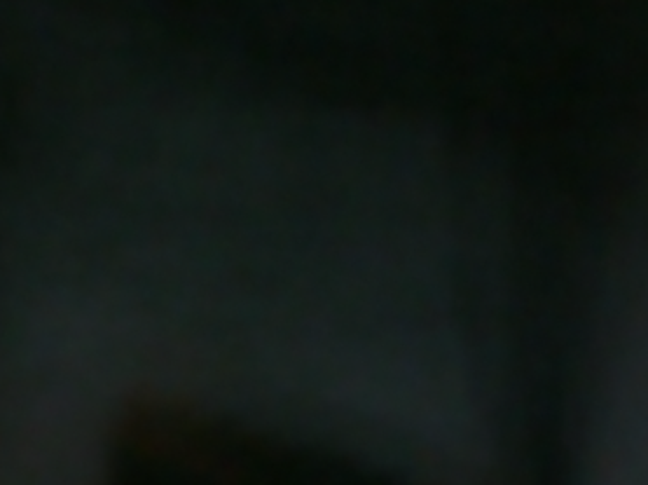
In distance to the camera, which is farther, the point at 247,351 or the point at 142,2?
the point at 247,351

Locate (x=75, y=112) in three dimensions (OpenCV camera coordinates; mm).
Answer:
(-21, -11, 109)

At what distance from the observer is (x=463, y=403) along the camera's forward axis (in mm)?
133

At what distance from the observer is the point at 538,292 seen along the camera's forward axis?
12.3 cm

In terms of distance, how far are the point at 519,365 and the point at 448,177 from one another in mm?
25

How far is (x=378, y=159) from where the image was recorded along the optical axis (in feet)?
0.369

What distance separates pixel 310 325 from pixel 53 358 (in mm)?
27

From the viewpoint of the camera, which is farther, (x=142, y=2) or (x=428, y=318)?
(x=428, y=318)

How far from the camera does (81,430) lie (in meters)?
0.135

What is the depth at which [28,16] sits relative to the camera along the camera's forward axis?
0.103m

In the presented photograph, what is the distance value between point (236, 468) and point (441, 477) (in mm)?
23

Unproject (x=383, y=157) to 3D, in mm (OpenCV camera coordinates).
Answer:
(5, -7, 112)

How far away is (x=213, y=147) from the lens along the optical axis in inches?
4.39

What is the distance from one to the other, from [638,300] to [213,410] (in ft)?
0.146

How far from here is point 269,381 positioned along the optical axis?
0.130 meters

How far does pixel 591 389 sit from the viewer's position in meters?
0.132

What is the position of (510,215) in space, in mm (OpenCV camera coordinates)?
(17, -2, 117)

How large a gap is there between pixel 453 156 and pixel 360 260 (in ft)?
0.047

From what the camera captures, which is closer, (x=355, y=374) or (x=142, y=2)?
(x=142, y=2)

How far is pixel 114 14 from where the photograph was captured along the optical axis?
4.05 inches

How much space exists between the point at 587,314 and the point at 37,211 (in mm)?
54
